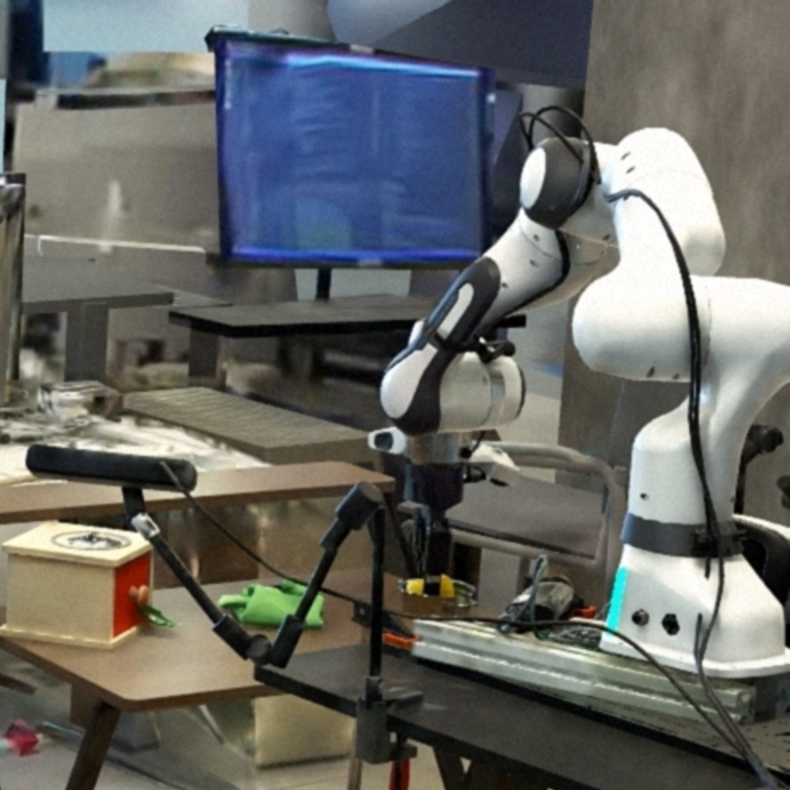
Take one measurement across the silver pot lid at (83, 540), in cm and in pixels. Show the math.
Real size ≈ 9.8 cm
Endpoints: (49, 540), (130, 540)
Apparent size = 130 - 49 = 81 px
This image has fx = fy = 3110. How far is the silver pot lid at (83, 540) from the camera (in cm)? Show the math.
Depth = focal length × real size / apparent size = 3110 × 9.8 / 81 = 376.3 cm
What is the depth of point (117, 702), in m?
3.499
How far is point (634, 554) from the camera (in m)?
3.244
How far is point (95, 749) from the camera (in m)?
3.571
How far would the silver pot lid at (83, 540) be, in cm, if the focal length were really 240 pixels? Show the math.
Depth = focal length × real size / apparent size = 240 × 9.8 / 81 = 29.0 cm
